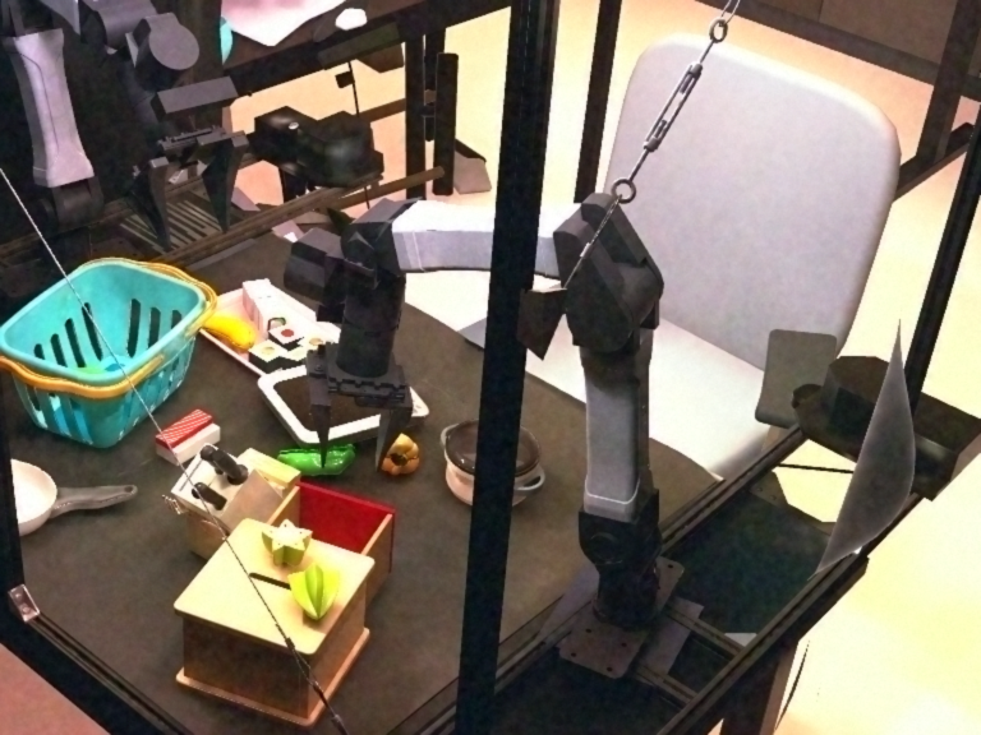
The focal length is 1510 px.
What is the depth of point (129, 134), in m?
2.285
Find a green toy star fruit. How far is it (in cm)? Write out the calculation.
Location: (285, 545)
Edge pixels: (261, 532), (303, 553)
Apparent size = sqrt((303 - 261)^2 + (553 - 532)^2) = 47 px
Real size: about 4.8 cm
Distance from the camera = focal length * real size / apparent size = 1510 * 4.8 / 47 = 154.2 cm
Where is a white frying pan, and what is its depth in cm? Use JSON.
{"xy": [31, 479], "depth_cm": 173.3}
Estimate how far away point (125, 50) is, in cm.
170.4
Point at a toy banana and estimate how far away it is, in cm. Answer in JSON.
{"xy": [216, 327], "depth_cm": 200.7}
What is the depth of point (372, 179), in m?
2.427
